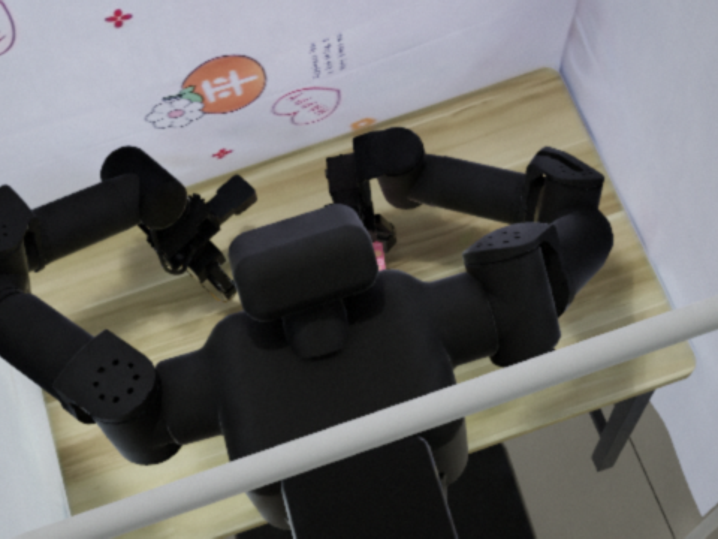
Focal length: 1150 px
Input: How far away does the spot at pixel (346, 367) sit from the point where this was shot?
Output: 1.22 m
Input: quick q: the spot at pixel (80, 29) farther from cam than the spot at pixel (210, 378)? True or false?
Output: true
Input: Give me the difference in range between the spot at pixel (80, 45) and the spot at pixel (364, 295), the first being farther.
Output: 0.28 m
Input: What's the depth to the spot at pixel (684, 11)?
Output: 1.43 m
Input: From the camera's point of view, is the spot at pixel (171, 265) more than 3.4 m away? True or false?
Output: false
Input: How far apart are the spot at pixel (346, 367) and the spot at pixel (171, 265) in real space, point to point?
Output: 0.56 m
